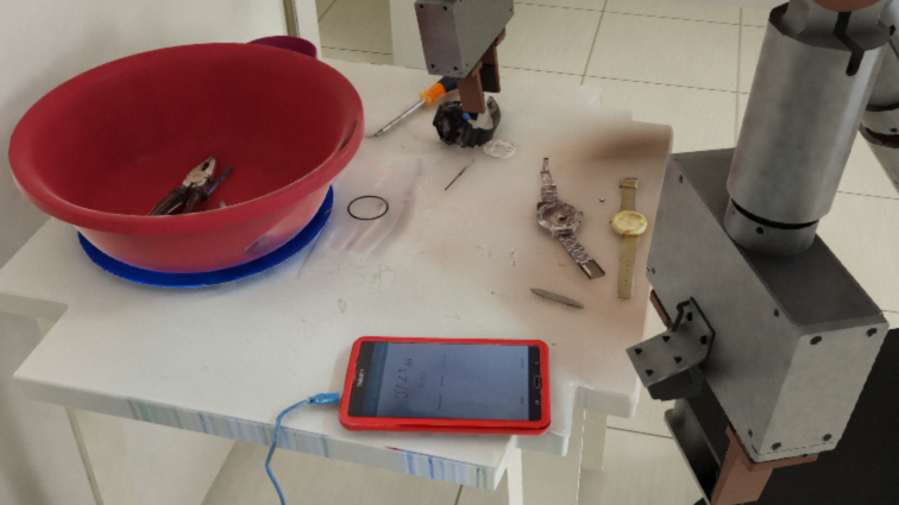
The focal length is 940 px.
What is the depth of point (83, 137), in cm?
104.8
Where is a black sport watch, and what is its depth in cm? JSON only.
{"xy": [448, 130], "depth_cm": 116.8}
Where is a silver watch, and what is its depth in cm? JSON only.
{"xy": [564, 216], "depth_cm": 105.7}
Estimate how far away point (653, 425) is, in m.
1.784
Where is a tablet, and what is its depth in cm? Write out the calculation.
Pixel: (402, 366)
Endpoints: (345, 382), (550, 388)
Size in the image = √((550 - 345)² + (388 - 382)²) = 205 px
Physical size ≈ 18.5 cm
Depth = focal length × physical size / size in the image = 940 × 18.5 / 205 = 84.8 cm
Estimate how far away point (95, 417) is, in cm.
102.0
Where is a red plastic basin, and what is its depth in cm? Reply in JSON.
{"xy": [109, 120], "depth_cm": 107.6}
